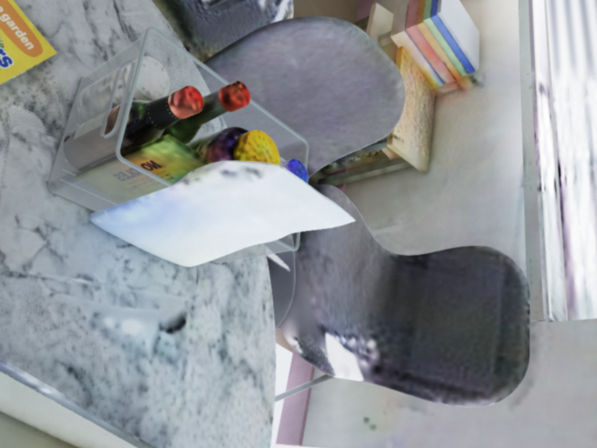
**Question:** What distance separates the book at [448, 4] from the camera?
**Answer:** 195.3 centimetres.

**Question:** Quick one: depth of the surface at [428, 14]?
**Answer:** 190.9 centimetres.

**Question:** Identify whichever of the surface at [439, 441] and the surface at [157, 318] lies farther from the camera.
**Answer:** The surface at [439, 441].

**Question:** Tell me the distance between the camera and the surface at [121, 44].
**Answer:** 68.0 centimetres.

**Question:** Straight-line distance, the book at [448, 4] to the surface at [428, 14]?
**Answer:** 10.3 centimetres.

**Question:** Depth of the surface at [102, 327] from the viewer?
**Answer:** 59.8 centimetres.

**Question:** In terms of depth, which comes first from the camera: the surface at [588, 411] or the surface at [240, 346]?
**Answer:** The surface at [240, 346].

**Question:** The surface at [102, 327] to the surface at [240, 346], how far?
**Answer:** 20.1 centimetres.

